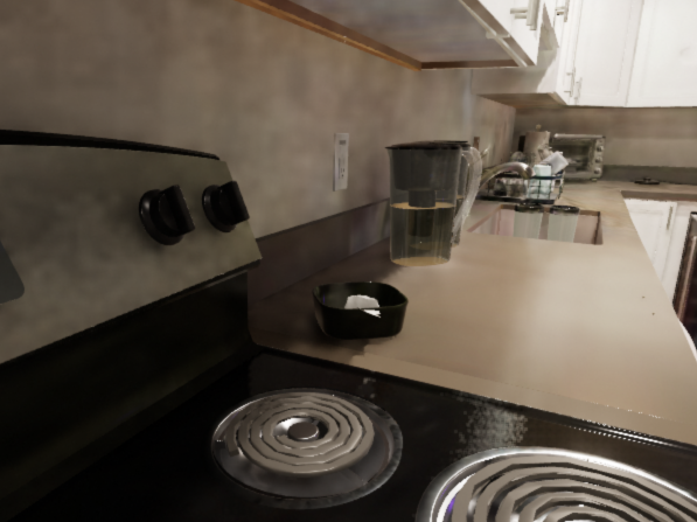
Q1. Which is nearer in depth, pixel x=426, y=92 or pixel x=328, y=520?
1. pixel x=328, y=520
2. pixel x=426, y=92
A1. 1. pixel x=328, y=520

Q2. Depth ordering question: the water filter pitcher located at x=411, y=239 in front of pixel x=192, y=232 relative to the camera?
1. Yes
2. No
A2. 2. No

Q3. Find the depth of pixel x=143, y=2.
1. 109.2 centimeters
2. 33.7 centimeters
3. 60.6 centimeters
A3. 3. 60.6 centimeters

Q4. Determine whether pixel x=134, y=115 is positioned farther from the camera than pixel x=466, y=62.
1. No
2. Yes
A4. 1. No

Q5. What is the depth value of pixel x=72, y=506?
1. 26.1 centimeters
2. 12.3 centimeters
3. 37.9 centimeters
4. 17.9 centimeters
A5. 3. 37.9 centimeters

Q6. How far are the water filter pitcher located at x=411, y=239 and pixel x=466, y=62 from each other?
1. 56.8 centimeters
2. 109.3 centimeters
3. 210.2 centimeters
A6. 1. 56.8 centimeters

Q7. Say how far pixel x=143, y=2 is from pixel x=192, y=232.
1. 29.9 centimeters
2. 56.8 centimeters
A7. 1. 29.9 centimeters

